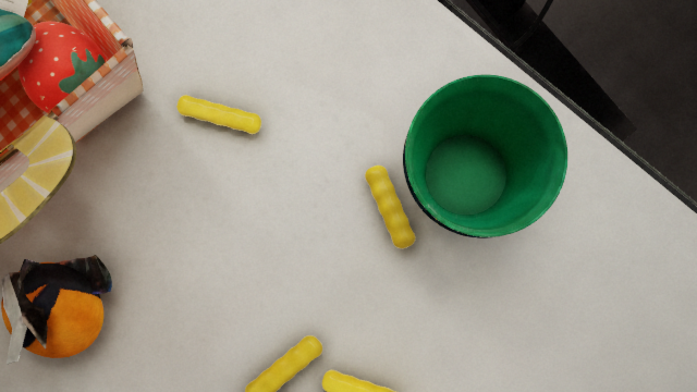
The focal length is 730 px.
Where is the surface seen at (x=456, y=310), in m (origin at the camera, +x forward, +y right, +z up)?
(0.440, 0.065, -0.069)

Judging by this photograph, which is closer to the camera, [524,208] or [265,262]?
[524,208]

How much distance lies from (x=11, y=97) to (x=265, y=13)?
0.169 meters

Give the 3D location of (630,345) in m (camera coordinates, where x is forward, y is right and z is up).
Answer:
(0.434, 0.168, -0.089)

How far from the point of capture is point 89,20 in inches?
15.76

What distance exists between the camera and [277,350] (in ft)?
1.447

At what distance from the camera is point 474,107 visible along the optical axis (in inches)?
15.59

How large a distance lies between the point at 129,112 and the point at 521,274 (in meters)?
0.264

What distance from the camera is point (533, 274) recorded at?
440 millimetres

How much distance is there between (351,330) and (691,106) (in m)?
1.104

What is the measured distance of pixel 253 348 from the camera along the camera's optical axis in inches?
17.39

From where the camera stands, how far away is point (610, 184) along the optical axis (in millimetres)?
445

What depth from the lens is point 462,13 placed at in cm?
52.4

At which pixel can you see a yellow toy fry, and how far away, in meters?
(237,119), 0.446 meters

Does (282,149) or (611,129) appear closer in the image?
(282,149)

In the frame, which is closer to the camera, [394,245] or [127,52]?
[127,52]

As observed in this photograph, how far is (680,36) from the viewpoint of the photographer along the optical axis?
133.5 centimetres

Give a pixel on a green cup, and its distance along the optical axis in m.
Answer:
[485, 135], 0.428 m

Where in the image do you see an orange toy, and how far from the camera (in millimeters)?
(54, 311), 398 millimeters

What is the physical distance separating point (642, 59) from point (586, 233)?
101.2 centimetres
